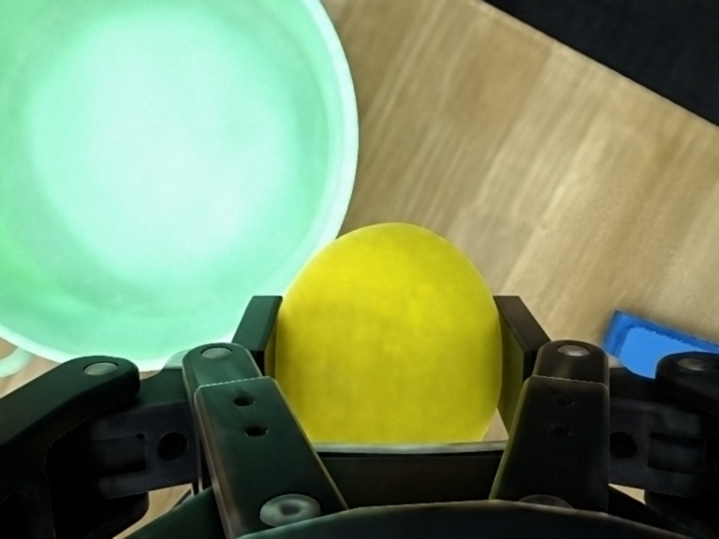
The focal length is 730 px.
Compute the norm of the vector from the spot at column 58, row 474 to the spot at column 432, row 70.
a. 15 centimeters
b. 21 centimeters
b.
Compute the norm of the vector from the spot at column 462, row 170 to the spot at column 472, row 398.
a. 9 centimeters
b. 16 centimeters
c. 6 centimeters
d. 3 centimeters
b.
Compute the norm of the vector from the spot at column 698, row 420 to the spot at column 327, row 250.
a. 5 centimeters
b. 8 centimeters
b.
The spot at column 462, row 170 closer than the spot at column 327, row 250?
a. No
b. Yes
a.
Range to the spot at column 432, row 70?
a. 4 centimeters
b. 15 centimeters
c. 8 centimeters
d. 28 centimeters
d.
